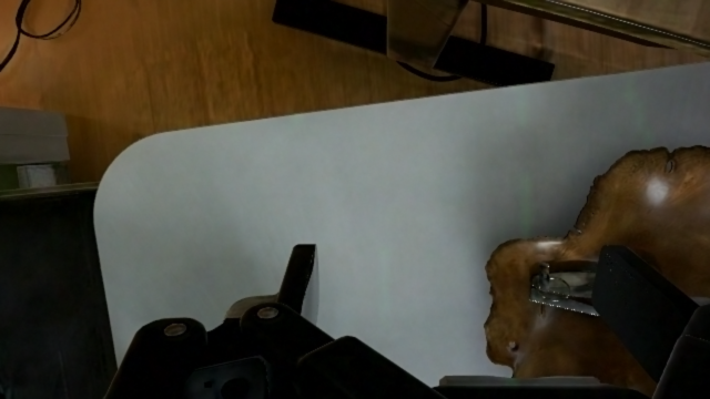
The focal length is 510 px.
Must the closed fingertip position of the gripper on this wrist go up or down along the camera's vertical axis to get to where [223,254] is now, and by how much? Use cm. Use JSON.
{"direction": "down", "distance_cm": 4.1}

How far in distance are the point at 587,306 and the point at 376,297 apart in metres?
0.205

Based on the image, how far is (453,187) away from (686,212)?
21.4cm

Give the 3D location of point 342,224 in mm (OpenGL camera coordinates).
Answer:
(-13, -26, -526)

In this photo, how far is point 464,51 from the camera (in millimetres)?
1082

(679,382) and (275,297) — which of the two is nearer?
(679,382)

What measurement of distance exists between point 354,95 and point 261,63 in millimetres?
244

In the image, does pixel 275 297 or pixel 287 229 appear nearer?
pixel 275 297

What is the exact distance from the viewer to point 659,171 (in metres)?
0.448

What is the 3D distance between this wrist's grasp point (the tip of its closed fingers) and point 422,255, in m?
0.359

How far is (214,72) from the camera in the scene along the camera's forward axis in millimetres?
1259

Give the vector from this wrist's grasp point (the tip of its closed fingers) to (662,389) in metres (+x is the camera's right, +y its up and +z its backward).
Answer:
(0.018, -0.013, 0.087)

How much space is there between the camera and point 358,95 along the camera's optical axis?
1237mm

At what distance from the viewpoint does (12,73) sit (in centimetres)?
130.0

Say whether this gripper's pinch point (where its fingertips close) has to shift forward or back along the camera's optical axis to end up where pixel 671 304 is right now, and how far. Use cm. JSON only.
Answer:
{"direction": "back", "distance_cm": 4.9}

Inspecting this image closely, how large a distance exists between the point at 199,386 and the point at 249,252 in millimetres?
442

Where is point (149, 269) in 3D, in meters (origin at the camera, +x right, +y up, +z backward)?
(-0.223, -0.076, -0.547)

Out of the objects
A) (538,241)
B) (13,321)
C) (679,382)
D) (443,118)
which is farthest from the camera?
(13,321)

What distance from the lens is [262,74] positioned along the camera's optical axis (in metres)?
1.251

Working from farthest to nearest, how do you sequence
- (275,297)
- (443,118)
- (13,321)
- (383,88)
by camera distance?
(383,88) > (13,321) > (443,118) > (275,297)

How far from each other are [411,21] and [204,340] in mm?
726

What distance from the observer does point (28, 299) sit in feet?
2.592

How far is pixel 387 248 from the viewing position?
52.4 cm

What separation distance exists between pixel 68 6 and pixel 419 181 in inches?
46.76

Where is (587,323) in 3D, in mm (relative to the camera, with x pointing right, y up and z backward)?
(231, -123, -504)

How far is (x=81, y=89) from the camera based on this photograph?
129.0cm

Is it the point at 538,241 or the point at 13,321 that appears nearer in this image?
the point at 538,241
